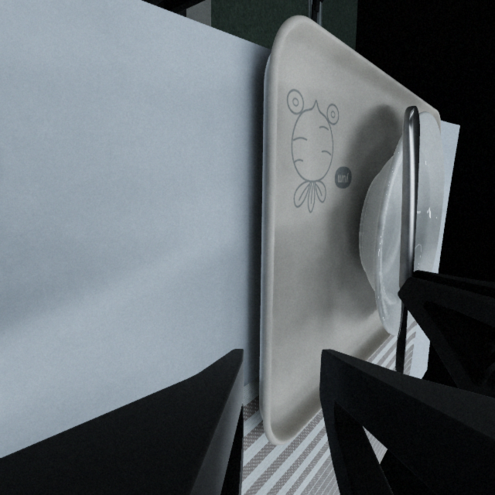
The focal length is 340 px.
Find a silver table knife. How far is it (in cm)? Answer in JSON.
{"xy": [414, 138], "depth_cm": 17.0}
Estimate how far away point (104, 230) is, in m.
0.127
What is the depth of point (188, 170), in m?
0.154
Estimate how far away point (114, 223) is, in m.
0.130
